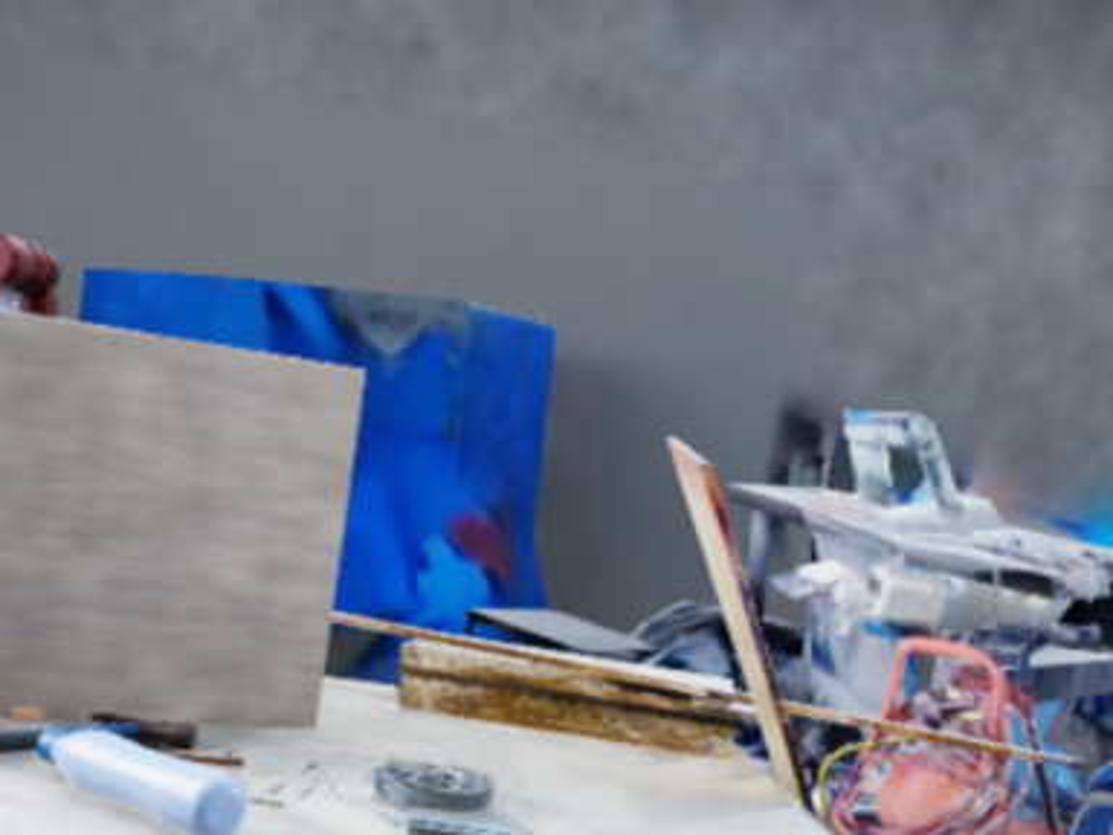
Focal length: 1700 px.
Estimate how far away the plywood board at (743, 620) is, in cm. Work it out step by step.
Actual span ≈ 41.9 cm
Edge pixels: (688, 449), (804, 805)
Span in the image = sqrt((804 - 688)^2 + (805 - 449)^2) = 374 px
Distance from the camera = focal length * actual span / span in the image = 1700 * 41.9 / 374 = 190.5 cm
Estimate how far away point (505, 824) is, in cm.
157.1
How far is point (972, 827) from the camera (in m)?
3.268
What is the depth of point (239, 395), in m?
1.786
